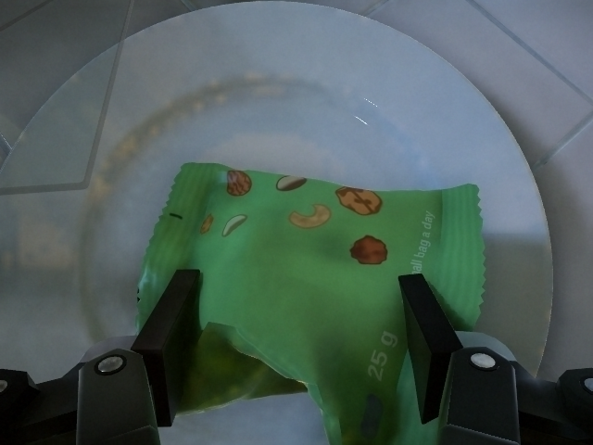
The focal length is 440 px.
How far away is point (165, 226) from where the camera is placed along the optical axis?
0.14m

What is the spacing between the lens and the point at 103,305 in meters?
0.17

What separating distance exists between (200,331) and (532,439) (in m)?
0.07

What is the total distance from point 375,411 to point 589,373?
0.04m

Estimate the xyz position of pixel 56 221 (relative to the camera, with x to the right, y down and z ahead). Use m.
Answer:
(-0.093, -0.001, 0.169)

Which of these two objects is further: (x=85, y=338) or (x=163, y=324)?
(x=85, y=338)

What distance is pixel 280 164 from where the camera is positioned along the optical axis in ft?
0.61

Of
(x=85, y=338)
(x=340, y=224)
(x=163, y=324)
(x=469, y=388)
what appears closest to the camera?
(x=469, y=388)

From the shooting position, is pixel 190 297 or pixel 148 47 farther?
pixel 148 47

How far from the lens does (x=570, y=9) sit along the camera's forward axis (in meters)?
0.22

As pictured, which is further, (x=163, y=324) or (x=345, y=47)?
(x=345, y=47)

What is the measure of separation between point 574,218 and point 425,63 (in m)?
0.09

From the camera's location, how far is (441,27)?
217 millimetres

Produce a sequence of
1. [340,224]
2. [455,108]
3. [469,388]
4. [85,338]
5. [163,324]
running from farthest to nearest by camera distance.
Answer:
[455,108], [85,338], [340,224], [163,324], [469,388]

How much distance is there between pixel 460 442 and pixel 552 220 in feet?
0.51

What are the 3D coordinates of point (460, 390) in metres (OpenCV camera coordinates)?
(0.029, 0.029, 0.076)

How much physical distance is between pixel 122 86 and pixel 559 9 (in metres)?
0.21

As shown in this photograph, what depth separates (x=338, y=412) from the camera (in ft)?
0.30

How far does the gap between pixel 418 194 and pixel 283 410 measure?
90 millimetres

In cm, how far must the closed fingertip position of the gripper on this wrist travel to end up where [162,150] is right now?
9.6

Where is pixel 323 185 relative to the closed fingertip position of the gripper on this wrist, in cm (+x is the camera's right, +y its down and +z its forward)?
(0.9, -3.3, 0.4)

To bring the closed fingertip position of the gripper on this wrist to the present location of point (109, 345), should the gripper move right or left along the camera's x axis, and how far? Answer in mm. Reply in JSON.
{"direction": "left", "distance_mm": 41}

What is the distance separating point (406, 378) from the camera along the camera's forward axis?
10.6 centimetres

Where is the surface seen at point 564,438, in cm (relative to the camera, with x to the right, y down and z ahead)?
(4.7, 3.8, 7.6)

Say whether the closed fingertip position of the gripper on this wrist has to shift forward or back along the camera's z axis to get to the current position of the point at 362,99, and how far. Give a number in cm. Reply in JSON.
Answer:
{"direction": "forward", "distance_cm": 5.4}

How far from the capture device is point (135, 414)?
0.234 ft

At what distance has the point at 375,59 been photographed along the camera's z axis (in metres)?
0.19
